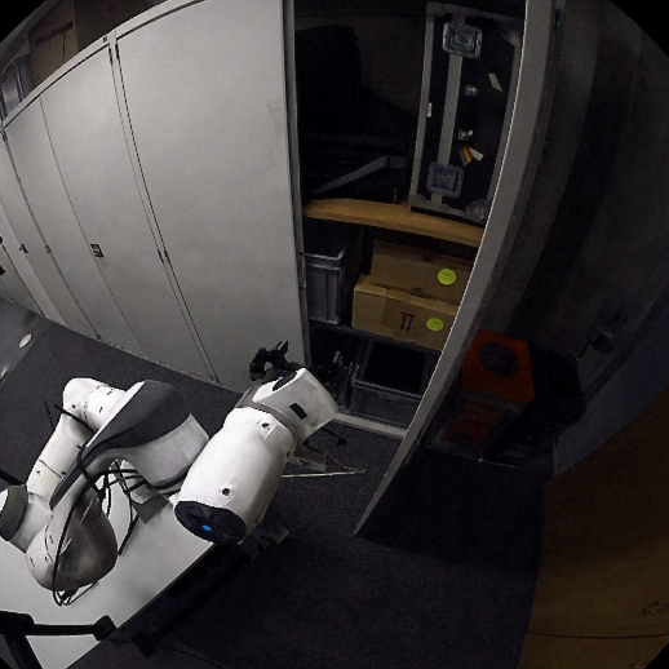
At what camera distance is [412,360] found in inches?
78.23

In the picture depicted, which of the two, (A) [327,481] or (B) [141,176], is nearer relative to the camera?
(B) [141,176]

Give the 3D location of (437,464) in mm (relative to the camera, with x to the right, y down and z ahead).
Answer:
(580, 721, 1564)

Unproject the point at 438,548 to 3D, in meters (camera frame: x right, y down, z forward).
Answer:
(0.531, 1.063, 1.232)

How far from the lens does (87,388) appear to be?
0.526 metres

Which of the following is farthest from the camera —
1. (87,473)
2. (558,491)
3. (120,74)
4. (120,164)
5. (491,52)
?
(558,491)

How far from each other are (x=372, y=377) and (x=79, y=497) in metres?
1.741

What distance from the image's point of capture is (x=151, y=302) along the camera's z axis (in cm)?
148.2

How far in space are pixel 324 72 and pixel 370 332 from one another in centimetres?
108.5

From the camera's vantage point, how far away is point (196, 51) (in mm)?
557

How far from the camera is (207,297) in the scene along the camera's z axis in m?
1.310

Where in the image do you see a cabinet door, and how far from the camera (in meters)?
(234, 156), 0.803 meters

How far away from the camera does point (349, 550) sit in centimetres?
124.3

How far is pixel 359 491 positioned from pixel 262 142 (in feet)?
5.171

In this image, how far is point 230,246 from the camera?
106.3cm

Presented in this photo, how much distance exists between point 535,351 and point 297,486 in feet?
4.506

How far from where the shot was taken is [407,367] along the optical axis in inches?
76.73

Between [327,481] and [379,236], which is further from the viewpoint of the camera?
[327,481]
